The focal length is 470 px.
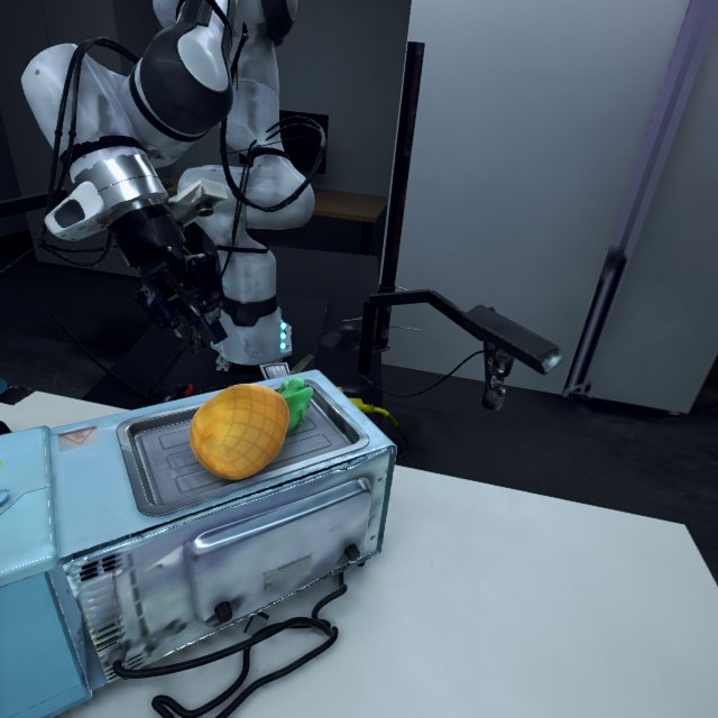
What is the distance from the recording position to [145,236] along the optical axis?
525mm

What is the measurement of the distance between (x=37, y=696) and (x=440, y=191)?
2192 millimetres

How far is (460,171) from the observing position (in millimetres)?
2135

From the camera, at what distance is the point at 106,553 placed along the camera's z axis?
363 mm

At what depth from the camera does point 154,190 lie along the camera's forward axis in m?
0.529

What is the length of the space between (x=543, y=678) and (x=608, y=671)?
7.7 cm

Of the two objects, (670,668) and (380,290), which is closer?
(670,668)

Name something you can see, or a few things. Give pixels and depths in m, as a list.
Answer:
- light blue appliance [310,522]: 0.457 m
- black power cord [266,679]: 0.466 m
- plush pineapple [220,429]: 0.399 m

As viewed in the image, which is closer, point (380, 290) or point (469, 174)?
point (380, 290)

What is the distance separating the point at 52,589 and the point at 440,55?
2.223 m

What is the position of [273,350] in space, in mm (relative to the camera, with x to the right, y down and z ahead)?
(-189, -18, 1025)

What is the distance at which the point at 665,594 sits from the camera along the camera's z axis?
1.978 ft

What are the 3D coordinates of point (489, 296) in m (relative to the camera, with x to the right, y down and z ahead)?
(0.665, -0.317, 2.374)

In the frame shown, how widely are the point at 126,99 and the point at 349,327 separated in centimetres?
86.0

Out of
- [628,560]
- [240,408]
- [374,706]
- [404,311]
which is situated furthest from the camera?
[404,311]

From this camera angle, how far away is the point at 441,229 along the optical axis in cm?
226.8

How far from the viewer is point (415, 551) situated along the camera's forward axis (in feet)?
2.054

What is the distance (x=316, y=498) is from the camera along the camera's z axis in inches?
18.22
